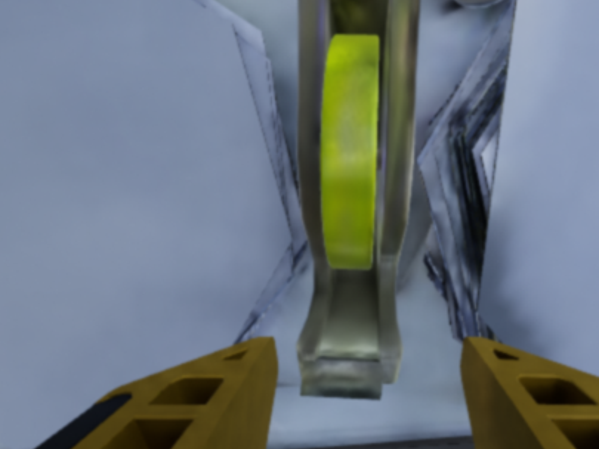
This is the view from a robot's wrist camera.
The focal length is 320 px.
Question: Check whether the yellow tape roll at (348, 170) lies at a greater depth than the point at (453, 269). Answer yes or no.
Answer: No

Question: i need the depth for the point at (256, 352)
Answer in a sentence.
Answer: The camera sees the point at (256, 352) at a depth of 82 mm.

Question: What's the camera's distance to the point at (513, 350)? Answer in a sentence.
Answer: The point at (513, 350) appears at a camera distance of 70 mm.

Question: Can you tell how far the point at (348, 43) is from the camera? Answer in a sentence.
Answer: The distance from the camera to the point at (348, 43) comes out to 131 mm.

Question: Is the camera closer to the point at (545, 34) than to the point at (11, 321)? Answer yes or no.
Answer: Yes

